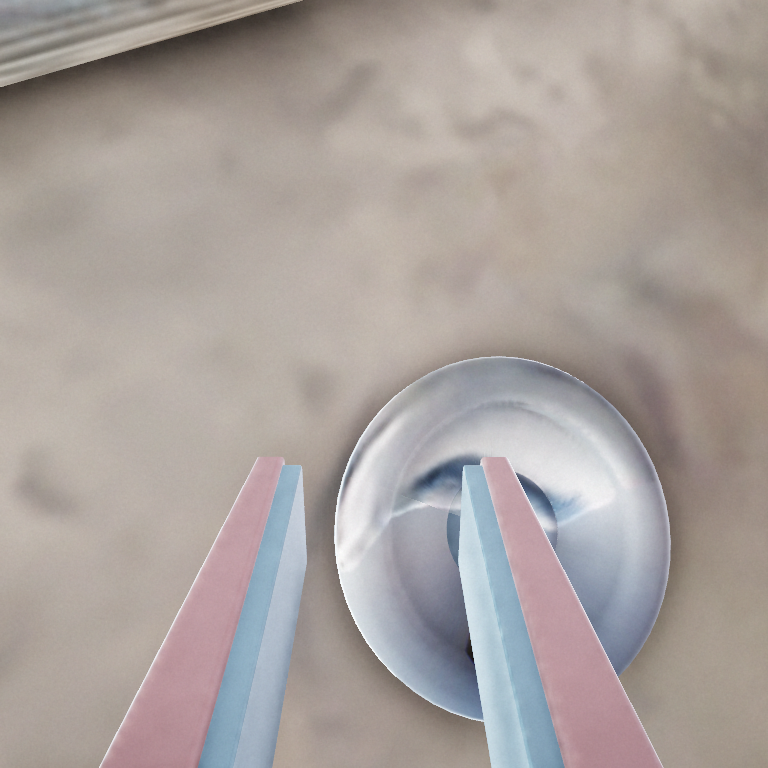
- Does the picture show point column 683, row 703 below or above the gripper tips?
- Point column 683, row 703 appears below the gripper tips in the picture.
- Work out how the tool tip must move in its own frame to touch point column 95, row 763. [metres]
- Approximately 0.06 metres left, 0.06 metres down and 0.01 metres forward.
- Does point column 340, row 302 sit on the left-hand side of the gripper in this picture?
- yep
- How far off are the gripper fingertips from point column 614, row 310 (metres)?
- Estimated at 0.11 metres.
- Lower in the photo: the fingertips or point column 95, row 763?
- Point column 95, row 763 is lower in the photo.
